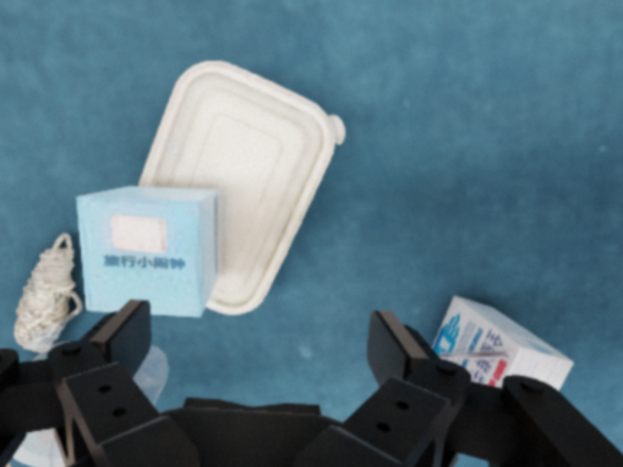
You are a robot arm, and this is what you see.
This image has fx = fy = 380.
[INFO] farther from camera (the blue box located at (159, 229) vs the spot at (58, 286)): The spot at (58, 286)
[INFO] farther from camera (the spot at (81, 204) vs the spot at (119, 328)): The spot at (81, 204)
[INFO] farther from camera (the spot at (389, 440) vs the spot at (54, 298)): The spot at (54, 298)
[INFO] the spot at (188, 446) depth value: 58 mm
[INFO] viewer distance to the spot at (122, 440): 57 mm
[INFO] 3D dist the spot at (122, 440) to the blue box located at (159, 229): 164 mm
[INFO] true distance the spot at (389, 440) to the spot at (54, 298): 357 mm
